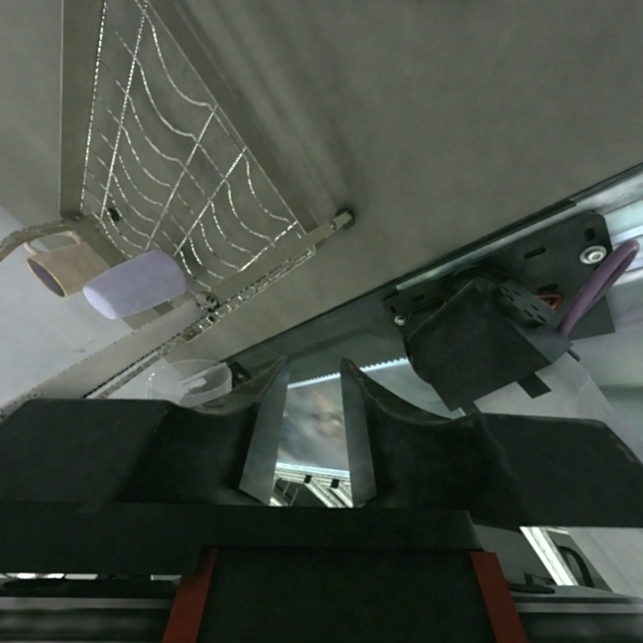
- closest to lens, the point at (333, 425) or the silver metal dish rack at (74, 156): the silver metal dish rack at (74, 156)
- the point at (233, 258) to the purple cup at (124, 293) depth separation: 0.072 m
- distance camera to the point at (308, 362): 0.448 m
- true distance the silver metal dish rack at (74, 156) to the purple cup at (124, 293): 0.191 m
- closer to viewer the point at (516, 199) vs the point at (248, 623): the point at (248, 623)
